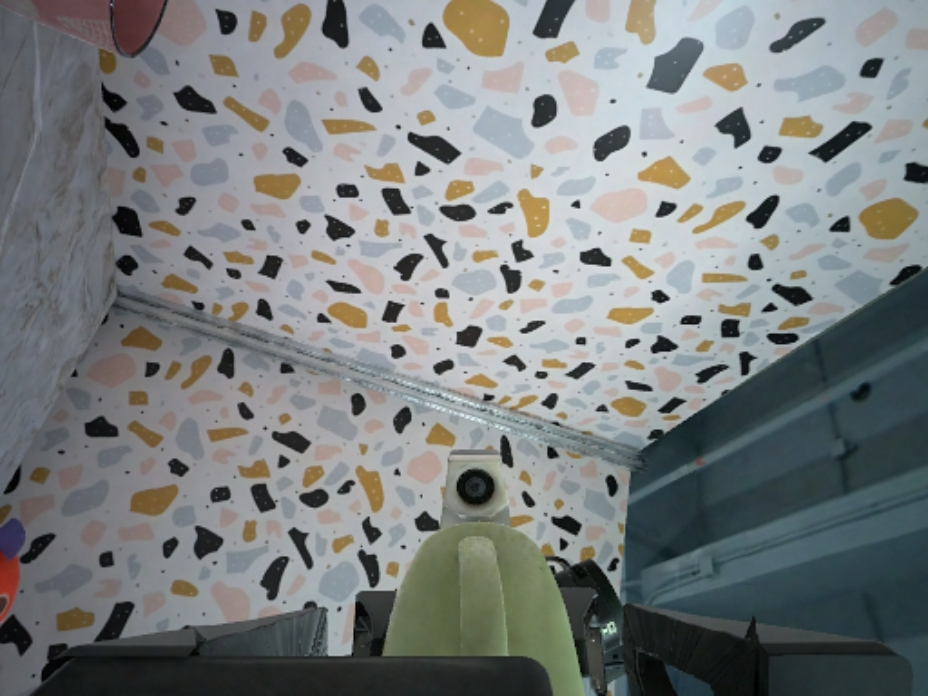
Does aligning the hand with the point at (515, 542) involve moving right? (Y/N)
Y.

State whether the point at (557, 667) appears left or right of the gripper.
right

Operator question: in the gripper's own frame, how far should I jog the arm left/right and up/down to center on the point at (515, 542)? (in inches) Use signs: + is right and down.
(0.8, 0.6)

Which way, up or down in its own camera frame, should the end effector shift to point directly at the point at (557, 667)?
down

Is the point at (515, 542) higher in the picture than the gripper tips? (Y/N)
Y.

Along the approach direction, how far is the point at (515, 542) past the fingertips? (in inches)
4.3

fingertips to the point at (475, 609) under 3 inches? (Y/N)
Y.

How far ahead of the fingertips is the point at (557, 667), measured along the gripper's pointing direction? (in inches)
2.5

